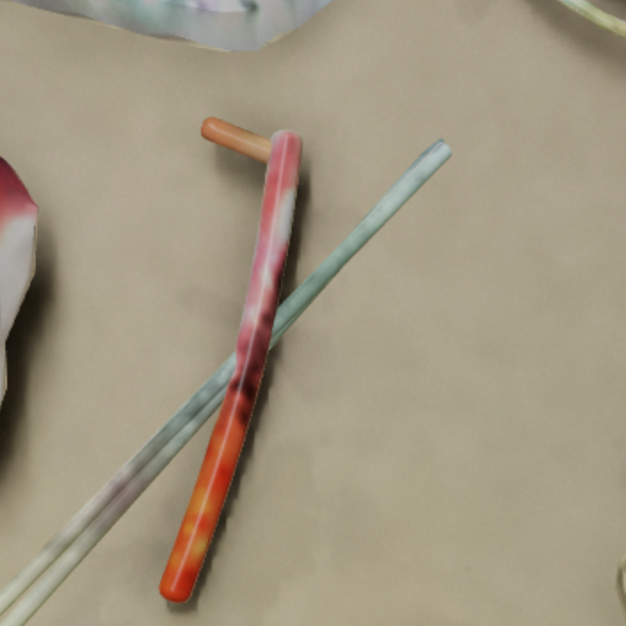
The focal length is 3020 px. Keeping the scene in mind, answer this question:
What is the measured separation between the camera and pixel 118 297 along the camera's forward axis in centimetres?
74.0

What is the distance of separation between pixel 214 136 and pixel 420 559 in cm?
11.3

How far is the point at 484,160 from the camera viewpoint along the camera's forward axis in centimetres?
75.0

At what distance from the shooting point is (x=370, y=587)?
72.0 cm

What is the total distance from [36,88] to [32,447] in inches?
3.61

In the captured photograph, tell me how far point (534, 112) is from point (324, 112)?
0.171 ft

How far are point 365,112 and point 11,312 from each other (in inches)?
4.28

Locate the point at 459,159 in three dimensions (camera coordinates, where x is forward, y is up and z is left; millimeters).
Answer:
(750, 38, -36)

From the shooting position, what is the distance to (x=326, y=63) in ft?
2.48

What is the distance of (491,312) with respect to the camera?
0.74 meters

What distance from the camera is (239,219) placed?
746mm

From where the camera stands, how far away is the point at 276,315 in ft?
2.38

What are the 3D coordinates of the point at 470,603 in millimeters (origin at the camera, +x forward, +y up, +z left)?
(719, -69, -38)

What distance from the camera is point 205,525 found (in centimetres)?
71.2

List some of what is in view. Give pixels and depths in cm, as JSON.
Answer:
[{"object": "thin pale rods", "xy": [157, 459], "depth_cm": 71.1}, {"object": "slender red-orange rod", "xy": [219, 473], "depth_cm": 71.4}]
